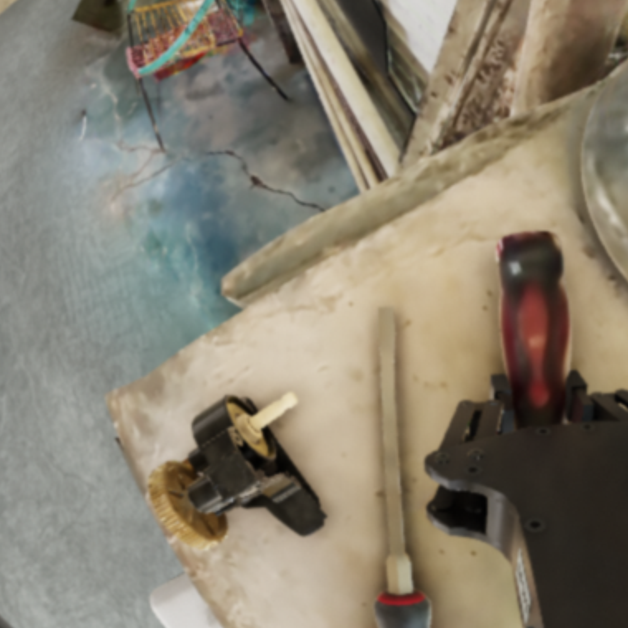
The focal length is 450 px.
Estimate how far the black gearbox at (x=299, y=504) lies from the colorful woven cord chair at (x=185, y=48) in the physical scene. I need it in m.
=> 1.419 m
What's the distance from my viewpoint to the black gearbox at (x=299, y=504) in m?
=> 0.207 m
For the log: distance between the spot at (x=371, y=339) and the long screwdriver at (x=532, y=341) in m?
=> 0.080 m
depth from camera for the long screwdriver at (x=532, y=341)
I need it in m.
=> 0.169 m
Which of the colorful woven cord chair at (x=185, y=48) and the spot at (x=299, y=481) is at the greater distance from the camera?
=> the colorful woven cord chair at (x=185, y=48)
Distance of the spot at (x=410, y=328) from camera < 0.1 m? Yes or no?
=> no
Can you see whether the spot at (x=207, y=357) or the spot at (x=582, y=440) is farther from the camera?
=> the spot at (x=207, y=357)
